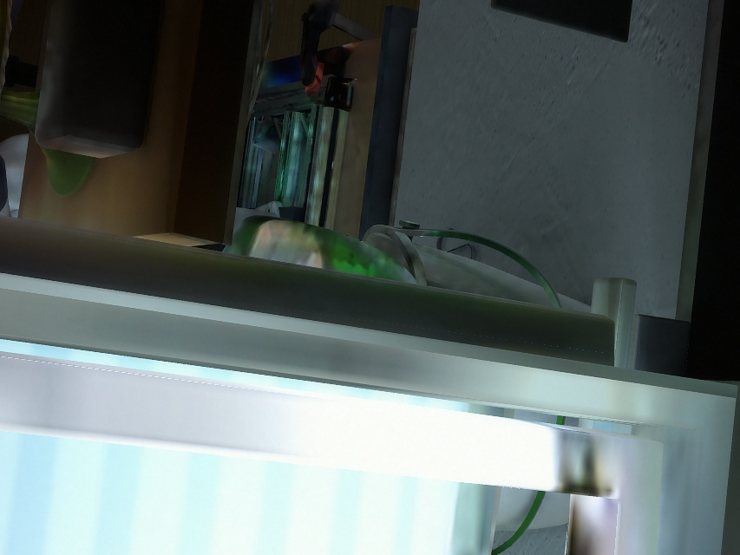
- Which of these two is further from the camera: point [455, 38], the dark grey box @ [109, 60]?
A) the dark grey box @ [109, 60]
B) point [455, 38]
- B)
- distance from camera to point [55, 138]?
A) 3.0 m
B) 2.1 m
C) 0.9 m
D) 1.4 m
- D)
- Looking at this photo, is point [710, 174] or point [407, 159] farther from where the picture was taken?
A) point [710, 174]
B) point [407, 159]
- B)
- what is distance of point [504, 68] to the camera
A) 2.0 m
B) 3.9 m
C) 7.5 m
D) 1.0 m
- A)
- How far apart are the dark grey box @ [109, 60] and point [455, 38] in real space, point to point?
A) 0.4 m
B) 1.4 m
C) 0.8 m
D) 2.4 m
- C)
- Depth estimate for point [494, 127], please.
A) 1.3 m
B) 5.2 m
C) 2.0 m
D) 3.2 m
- C)
